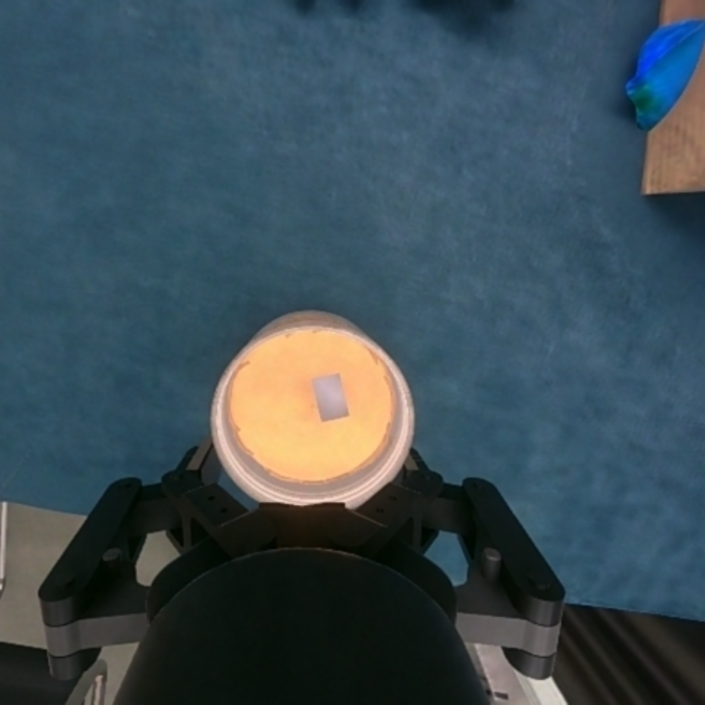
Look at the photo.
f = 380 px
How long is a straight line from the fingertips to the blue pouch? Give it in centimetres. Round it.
Around 24 centimetres to the blue pouch.
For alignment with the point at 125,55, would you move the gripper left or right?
That's left.
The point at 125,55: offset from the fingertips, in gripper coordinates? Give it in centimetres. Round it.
The TCP reaches the point at 125,55 after a tool-frame translation of 9 centimetres to the left, 20 centimetres up and 3 centimetres forward.
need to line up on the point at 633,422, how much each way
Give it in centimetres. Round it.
I'd say 20 centimetres to the right and 1 centimetre up.
